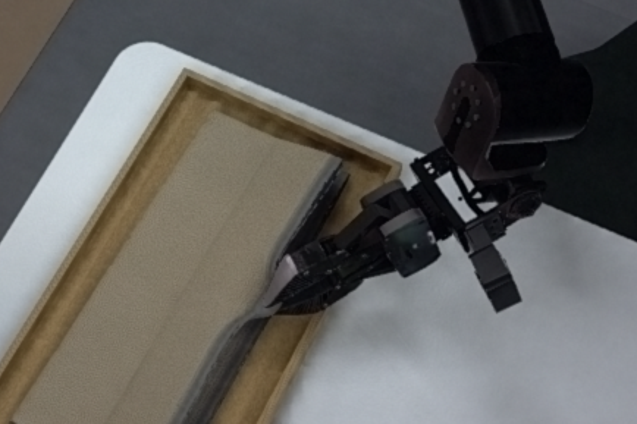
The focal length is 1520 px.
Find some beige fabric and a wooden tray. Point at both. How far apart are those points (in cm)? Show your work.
Beige fabric: at (203, 273), depth: about 152.3 cm
Wooden tray: at (66, 267), depth: about 154.6 cm
Difference in the image plane: about 13.9 cm
Depth difference = 154.6 - 152.3 = 2.3 cm
Distance = sqrt(difference in the image plane^2 + depth difference^2) = sqrt(13.9^2 + 2.3^2) = 14.1 cm
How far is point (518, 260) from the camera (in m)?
1.556
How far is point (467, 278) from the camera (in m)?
1.548
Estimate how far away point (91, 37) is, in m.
2.635
